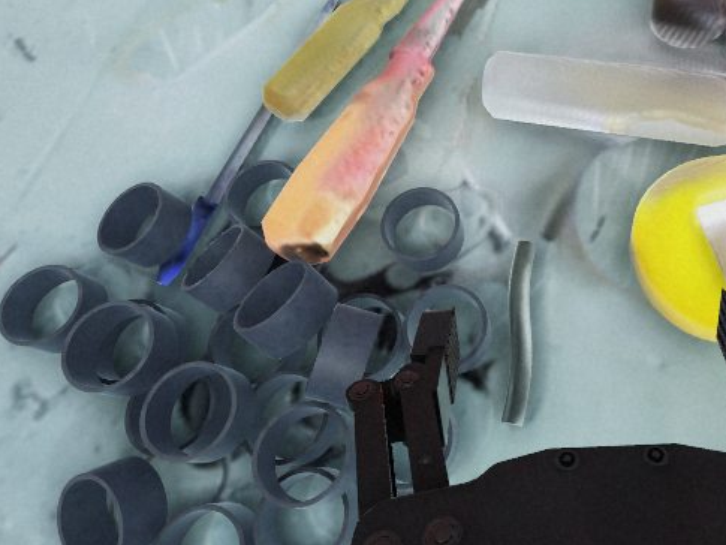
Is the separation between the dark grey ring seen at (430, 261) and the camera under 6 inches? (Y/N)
N.
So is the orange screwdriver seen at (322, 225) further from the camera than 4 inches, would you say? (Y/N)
Y.
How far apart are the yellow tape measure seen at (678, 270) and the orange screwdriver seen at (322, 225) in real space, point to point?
4.8 inches.
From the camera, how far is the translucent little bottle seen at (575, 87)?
8.8 inches.
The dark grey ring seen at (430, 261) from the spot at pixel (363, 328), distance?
1.8 inches.
